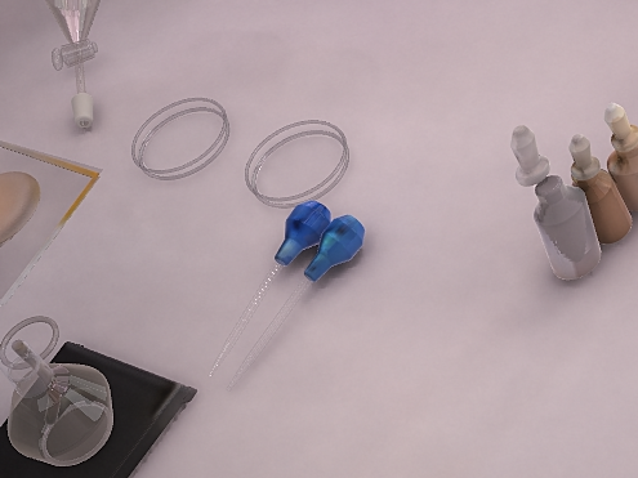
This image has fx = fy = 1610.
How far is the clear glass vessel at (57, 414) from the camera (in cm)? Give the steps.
True size ≈ 7.1 cm
Endpoints: (9, 414), (113, 414)
Size in pixels = 113 - 9 = 104 px
Distance from the camera = focal length × true size / size in pixels = 1610 × 7.1 / 104 = 109.9 cm
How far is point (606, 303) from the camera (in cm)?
109.2
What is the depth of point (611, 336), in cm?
107.1
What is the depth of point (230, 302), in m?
1.212
